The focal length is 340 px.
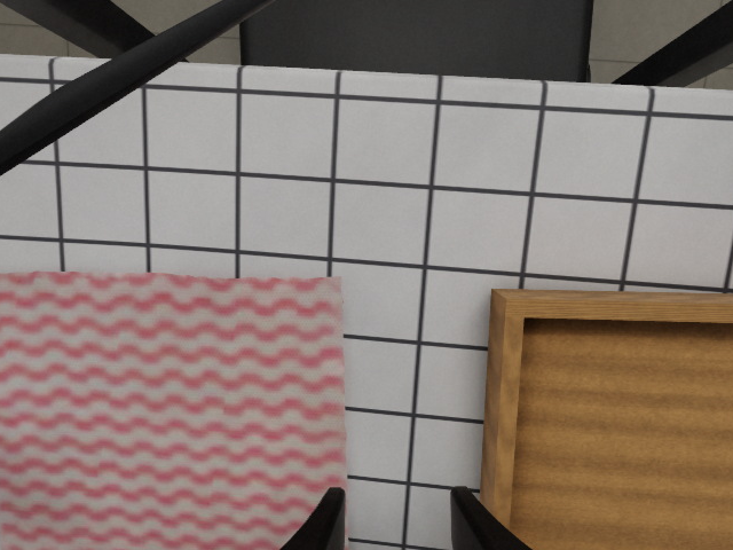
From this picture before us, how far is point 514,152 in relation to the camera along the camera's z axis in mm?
159

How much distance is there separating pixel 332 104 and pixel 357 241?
66 millimetres

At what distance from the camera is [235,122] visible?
17.1 centimetres

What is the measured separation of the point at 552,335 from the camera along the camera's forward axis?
16.1cm

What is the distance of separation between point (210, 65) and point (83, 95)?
0.126 meters

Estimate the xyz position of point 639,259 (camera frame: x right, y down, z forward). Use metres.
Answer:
(0.132, -0.007, 0.160)

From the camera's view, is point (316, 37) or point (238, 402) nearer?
point (238, 402)

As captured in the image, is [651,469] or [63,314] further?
[63,314]

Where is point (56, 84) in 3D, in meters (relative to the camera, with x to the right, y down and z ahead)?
(-0.153, -0.094, 0.178)

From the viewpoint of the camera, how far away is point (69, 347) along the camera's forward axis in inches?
7.70

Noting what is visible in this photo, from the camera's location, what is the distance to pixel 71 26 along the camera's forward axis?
31.0 centimetres

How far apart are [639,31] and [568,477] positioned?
3.505 ft

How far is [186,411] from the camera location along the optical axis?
0.193 metres

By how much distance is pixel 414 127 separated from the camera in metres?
0.163

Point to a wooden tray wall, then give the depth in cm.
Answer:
[722,309], 13.6 cm

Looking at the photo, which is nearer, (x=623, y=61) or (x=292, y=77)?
(x=292, y=77)

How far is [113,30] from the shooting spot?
13.31 inches

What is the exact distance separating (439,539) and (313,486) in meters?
0.077
